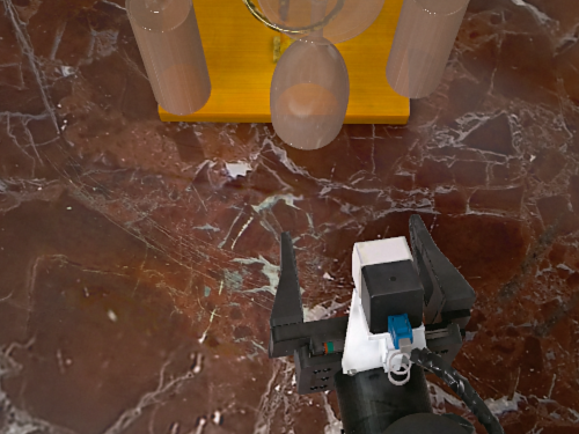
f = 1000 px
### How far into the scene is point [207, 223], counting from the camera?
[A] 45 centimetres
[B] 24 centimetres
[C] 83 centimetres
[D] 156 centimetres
C

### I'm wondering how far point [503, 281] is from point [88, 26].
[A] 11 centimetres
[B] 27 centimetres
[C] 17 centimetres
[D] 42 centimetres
D

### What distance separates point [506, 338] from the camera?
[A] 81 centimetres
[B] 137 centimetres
A

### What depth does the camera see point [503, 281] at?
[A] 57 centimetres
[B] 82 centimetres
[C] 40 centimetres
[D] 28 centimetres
B

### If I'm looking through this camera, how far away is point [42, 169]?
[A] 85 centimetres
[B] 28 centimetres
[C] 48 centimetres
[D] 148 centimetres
A

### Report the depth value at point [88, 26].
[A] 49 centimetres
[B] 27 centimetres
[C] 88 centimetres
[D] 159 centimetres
C

